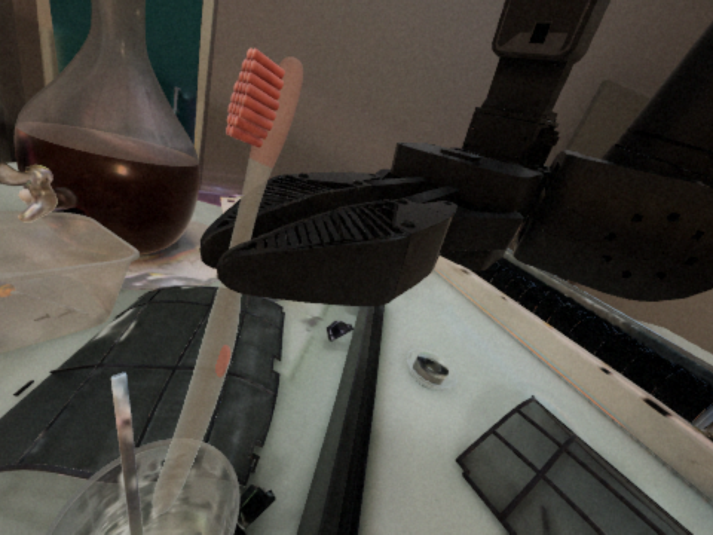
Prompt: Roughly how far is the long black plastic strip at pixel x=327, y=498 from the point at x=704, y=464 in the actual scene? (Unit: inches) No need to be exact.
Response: 22

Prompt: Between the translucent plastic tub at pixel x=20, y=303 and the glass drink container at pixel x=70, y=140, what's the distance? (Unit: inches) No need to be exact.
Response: 9

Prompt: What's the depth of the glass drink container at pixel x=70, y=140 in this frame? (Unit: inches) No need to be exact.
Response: 15

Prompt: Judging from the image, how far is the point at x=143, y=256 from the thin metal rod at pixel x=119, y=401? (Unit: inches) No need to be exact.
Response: 20

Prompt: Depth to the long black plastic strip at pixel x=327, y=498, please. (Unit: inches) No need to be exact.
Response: 8

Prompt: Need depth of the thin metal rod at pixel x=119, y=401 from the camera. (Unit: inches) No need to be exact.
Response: 5

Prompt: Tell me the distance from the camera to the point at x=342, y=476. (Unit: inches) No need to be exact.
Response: 10

